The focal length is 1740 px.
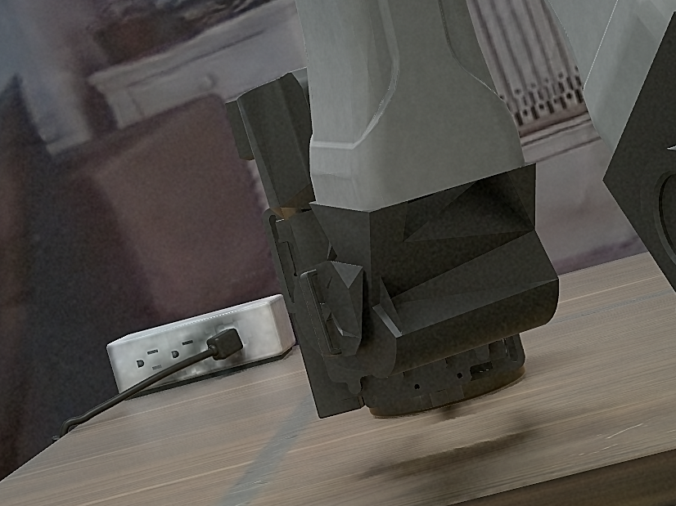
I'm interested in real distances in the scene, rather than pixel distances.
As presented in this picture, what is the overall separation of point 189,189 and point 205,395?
230mm

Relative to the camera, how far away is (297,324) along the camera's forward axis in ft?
2.664

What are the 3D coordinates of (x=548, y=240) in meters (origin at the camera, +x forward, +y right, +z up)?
(1.440, 0.175, 0.010)

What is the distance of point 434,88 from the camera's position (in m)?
0.596

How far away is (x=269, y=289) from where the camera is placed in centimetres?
147.0

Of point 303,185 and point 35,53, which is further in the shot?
point 35,53

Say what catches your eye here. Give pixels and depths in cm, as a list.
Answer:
- white power strip (145, 352): 140.7 cm

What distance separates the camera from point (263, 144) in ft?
2.255

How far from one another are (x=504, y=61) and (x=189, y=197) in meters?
0.287

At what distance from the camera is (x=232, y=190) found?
1463 millimetres

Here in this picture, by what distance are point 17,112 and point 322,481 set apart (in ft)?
2.389

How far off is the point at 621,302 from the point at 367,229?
60.8 cm

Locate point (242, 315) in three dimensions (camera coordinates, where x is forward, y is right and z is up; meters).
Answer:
(1.394, -0.077, -0.051)

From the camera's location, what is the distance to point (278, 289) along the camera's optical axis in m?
1.469

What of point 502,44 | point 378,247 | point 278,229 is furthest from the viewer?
point 502,44

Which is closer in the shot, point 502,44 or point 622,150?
point 622,150

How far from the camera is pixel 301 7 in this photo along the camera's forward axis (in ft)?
2.036

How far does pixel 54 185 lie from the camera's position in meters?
1.483
